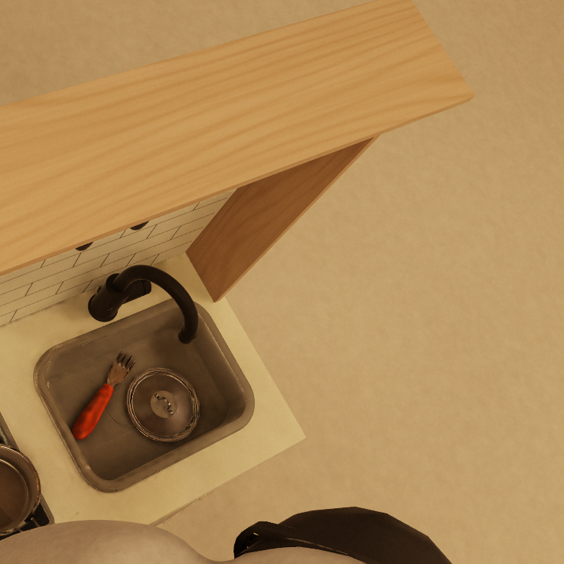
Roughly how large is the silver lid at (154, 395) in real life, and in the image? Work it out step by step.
Physical span ~ 9.7 cm
Edge pixels: (135, 376), (190, 432)
Apparent span = sqrt((190 - 135)**2 + (432 - 376)**2) = 78 px
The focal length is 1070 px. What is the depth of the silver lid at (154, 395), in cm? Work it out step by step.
Depth = focal length * physical span / apparent span = 1070 * 9.7 / 78 = 133.1 cm
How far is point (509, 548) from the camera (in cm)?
217.2
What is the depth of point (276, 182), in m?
1.160
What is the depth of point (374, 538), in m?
0.516
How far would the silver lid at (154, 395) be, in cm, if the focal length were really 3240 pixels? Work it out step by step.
Depth = focal length * physical span / apparent span = 3240 * 9.7 / 78 = 402.9 cm
